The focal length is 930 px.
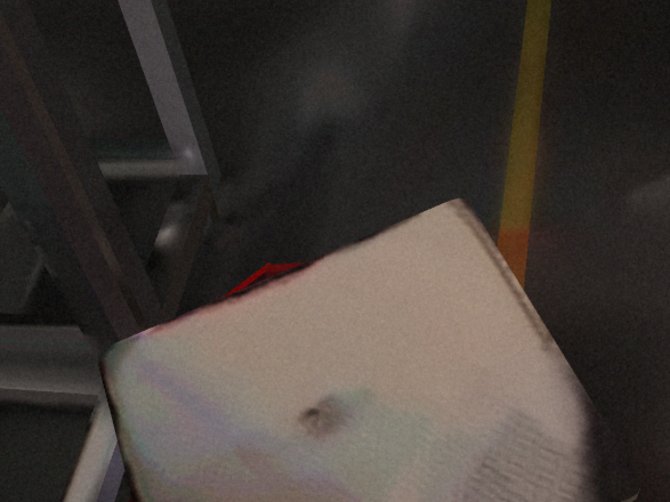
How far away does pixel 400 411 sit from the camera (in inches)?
27.35

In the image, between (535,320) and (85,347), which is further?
(85,347)

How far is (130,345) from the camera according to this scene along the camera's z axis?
76.7cm

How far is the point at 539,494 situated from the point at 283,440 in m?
0.19

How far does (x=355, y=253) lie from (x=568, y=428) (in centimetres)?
23.5

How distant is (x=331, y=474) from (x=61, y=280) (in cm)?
41.4

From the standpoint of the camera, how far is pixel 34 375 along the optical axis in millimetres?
1104

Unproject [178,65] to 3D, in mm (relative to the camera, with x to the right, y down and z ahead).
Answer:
(-195, -231, 1159)

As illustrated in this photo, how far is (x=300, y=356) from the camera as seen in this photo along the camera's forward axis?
73.8 cm

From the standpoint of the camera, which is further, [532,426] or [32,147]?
[32,147]

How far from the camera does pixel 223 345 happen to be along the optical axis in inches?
29.72

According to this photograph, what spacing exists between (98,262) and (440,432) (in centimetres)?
44.3

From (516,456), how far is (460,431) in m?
0.04

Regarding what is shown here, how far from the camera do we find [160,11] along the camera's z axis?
3.603ft

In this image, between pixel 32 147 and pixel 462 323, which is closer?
pixel 462 323

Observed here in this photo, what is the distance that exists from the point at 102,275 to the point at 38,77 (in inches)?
9.00

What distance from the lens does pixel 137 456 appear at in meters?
0.70

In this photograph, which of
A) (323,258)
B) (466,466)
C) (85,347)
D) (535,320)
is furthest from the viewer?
(85,347)

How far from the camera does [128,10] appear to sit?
3.564 ft

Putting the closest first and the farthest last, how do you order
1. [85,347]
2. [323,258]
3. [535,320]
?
1. [535,320]
2. [323,258]
3. [85,347]

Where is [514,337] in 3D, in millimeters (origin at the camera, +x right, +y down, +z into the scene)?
(139, 67, 724)

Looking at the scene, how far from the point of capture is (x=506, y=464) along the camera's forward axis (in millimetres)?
656

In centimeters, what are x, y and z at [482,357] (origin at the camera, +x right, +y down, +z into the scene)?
(11.3, 8.1, 71.6)
